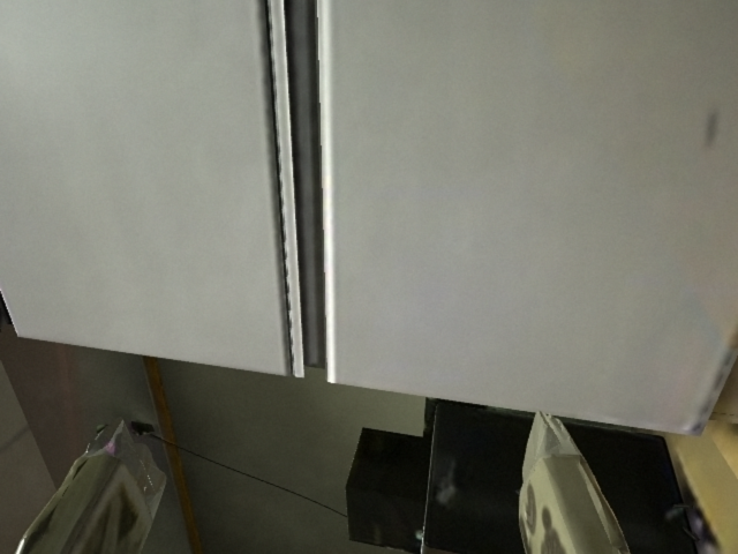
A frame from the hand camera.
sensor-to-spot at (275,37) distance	263 mm
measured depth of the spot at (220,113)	288 mm
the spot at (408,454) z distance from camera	857 mm
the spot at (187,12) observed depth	266 mm
